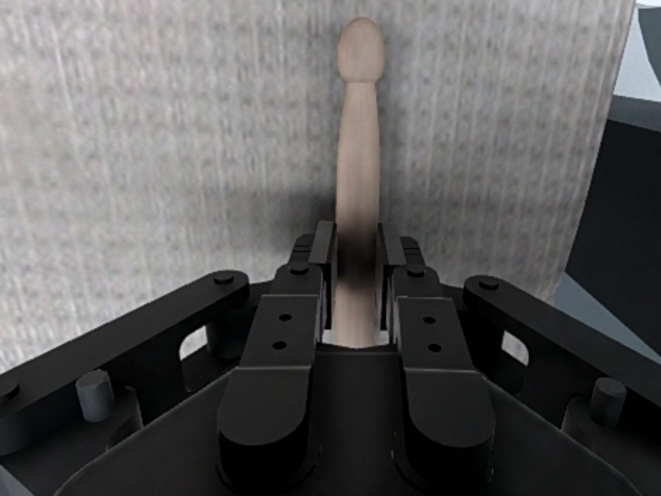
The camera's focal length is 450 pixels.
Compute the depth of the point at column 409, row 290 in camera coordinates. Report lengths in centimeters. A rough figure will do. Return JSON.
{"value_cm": 11}
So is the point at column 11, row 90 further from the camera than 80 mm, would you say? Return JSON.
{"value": true}
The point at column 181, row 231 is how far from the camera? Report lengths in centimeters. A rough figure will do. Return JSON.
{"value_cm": 18}
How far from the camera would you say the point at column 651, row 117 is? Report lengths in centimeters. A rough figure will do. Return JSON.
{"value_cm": 33}
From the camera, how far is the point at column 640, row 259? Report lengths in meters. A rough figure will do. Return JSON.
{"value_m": 0.30}
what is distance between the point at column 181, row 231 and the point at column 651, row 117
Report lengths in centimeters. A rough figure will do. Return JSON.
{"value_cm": 36}
